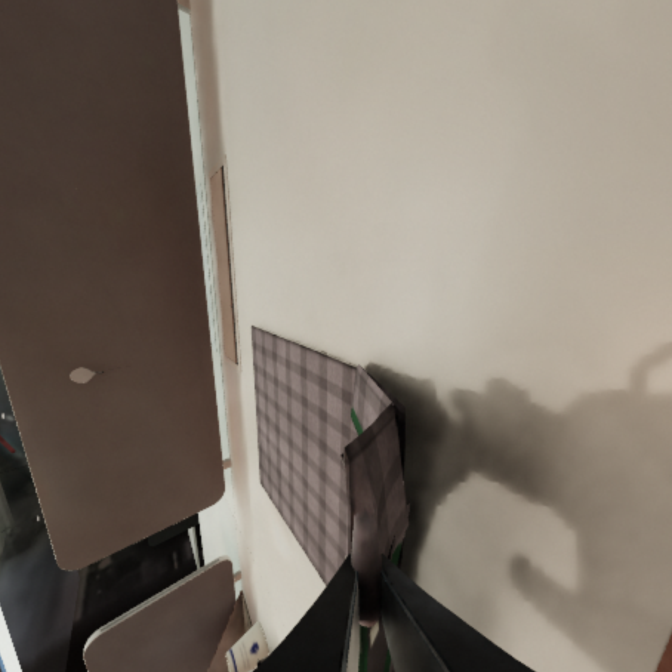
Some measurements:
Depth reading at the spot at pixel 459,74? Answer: 15.1 centimetres
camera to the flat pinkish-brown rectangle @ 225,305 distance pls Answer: 56.0 centimetres
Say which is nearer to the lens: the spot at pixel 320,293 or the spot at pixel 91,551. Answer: the spot at pixel 320,293
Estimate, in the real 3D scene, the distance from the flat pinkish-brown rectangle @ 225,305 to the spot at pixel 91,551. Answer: 58.9 centimetres
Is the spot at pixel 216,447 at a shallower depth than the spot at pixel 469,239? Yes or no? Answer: no
